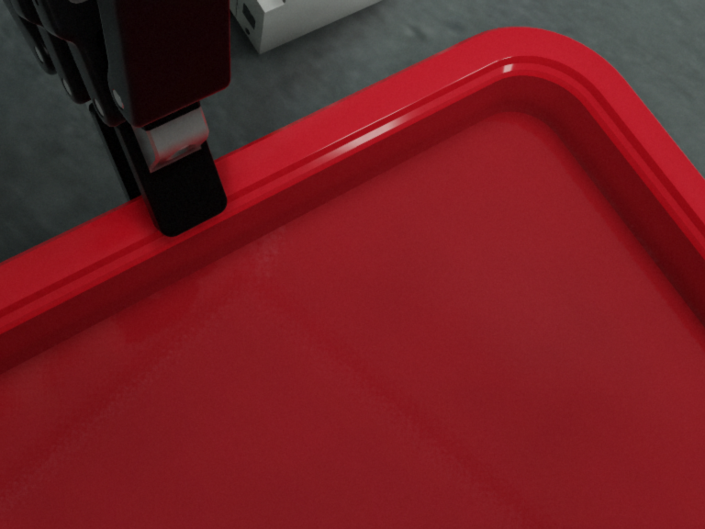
Query: is pixel (418, 449) further away than 12 cm from cam
Result: Yes.
Query: depth of pixel (142, 469)
A rough figure will do. Tell me briefly.
Result: Maybe 27 cm.
Query: what is distance of pixel (637, 400) to the camera
A rough figure will do. Tell me briefly.
Result: About 31 cm from the camera.
